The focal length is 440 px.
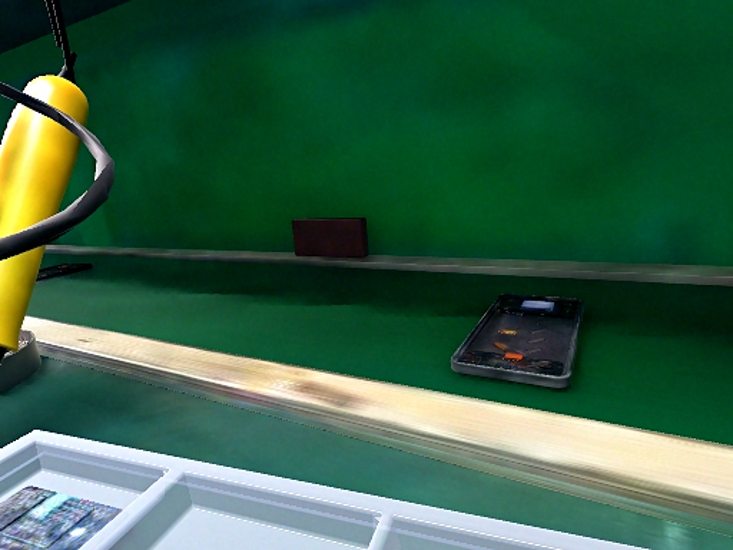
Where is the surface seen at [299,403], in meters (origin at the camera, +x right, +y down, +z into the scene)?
(-0.041, 0.079, 0.272)

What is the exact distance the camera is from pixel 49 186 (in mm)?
276

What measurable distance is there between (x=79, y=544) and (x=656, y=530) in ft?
0.73

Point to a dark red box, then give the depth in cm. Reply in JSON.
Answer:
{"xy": [334, 237], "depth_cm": 70.9}

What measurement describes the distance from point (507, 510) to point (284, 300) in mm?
392

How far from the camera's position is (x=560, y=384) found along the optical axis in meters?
0.28

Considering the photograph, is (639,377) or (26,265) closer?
(26,265)

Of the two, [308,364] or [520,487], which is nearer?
[520,487]

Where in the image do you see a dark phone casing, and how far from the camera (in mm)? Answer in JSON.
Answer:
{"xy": [510, 324], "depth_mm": 388}

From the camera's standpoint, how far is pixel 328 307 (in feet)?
1.62

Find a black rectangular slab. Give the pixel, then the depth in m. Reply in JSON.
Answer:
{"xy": [80, 267], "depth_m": 0.822}

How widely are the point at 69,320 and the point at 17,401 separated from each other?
0.23 meters

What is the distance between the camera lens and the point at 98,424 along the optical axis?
0.28m

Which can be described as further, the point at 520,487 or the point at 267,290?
the point at 267,290

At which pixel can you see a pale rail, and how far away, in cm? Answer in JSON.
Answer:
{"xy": [593, 459], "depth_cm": 20.3}

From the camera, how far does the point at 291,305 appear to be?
0.51 metres

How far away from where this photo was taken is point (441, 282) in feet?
1.83

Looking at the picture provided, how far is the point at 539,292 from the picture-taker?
0.49m

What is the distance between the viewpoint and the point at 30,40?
3.332 feet

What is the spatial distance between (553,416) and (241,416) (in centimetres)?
18.2

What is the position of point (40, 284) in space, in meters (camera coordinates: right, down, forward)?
(-0.546, 0.016, 0.741)
